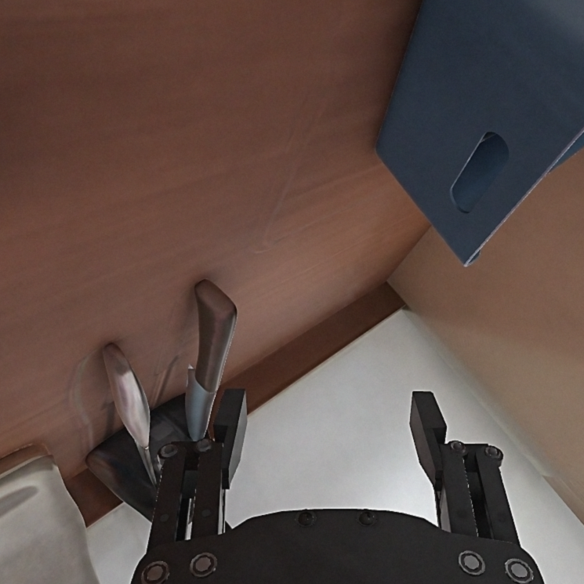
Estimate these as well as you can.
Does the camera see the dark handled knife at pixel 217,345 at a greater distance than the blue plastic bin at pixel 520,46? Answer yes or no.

Yes

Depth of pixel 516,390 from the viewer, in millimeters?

711

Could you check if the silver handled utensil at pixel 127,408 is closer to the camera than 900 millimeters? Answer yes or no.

Yes

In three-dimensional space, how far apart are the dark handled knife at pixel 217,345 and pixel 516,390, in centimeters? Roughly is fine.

52

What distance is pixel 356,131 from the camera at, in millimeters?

317

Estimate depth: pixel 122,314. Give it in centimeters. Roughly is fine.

32

